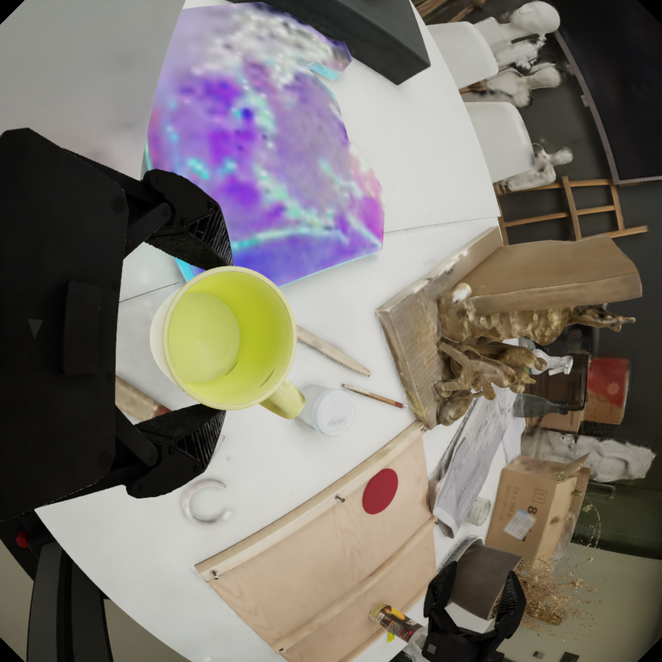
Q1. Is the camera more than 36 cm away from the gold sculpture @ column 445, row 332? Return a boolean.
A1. True

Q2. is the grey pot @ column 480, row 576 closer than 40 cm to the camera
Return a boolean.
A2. False

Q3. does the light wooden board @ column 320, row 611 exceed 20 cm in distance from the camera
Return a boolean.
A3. True

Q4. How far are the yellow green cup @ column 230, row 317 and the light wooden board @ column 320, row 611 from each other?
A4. ~57.2 cm.

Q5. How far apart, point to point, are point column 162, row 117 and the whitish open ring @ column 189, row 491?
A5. ~42.9 cm.

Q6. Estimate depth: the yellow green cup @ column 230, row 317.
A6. ~25.1 cm.

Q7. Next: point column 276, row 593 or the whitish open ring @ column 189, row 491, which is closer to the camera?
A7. The whitish open ring @ column 189, row 491.

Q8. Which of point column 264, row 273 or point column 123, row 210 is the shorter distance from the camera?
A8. Point column 123, row 210.

